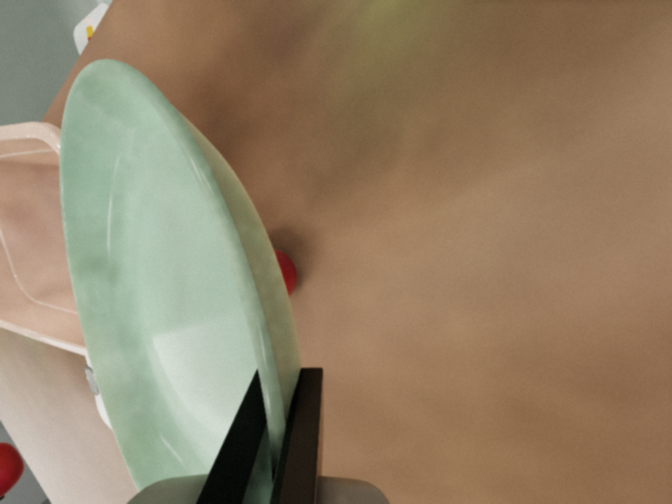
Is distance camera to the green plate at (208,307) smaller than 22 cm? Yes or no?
yes

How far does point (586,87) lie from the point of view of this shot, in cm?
That's 21.1 cm.

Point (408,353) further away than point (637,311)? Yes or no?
yes

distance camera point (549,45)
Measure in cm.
The depth is 21.3 cm.

